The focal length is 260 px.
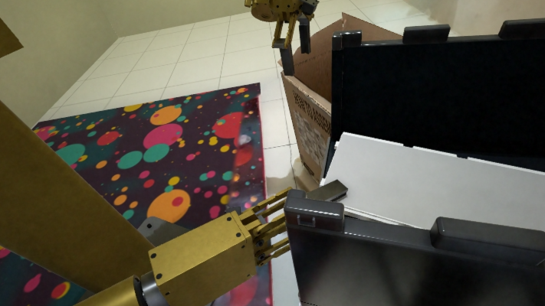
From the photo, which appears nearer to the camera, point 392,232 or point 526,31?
point 392,232

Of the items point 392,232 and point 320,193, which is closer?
point 392,232

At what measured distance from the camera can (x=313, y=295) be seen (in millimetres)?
289

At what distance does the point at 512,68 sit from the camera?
0.352 meters

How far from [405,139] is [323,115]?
249 mm

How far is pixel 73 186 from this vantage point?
1.686 ft

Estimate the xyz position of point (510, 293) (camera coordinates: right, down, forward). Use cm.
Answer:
(16.0, 9.4, 17.4)

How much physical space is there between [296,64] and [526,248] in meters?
0.780

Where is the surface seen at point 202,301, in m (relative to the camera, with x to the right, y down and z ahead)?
(-0.075, 0.161, 0.280)

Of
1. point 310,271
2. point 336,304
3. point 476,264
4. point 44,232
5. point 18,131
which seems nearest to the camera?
point 476,264

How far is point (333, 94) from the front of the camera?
1.472ft

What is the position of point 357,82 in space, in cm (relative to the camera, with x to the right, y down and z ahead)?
(14.0, -11.6, 42.5)

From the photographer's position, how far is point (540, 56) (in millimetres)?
334

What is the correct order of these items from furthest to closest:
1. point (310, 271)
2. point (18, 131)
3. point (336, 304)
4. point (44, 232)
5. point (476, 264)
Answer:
point (44, 232) > point (18, 131) > point (336, 304) > point (310, 271) > point (476, 264)

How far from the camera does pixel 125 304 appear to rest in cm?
23.2

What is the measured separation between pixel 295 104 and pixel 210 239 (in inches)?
25.88

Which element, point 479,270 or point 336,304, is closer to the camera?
point 479,270

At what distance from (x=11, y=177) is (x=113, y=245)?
0.881 ft

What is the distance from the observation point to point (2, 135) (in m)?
0.407

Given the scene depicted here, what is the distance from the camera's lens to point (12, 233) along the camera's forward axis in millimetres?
440

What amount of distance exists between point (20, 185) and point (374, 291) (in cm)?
55.9

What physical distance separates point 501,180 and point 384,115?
0.188 metres

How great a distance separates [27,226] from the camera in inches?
18.03
